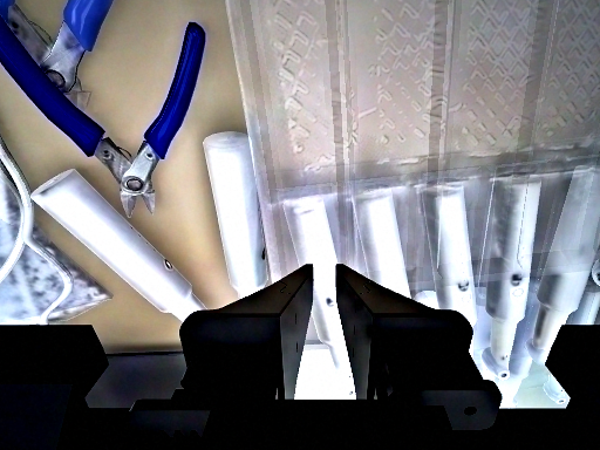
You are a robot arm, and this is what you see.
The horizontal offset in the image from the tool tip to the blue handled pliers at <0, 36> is 6 in left.
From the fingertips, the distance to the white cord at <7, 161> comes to 8 in.
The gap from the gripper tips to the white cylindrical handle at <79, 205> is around 6 in.
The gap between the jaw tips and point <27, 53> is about 7 in.
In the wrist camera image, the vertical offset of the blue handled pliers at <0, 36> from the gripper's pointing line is 4 in up.
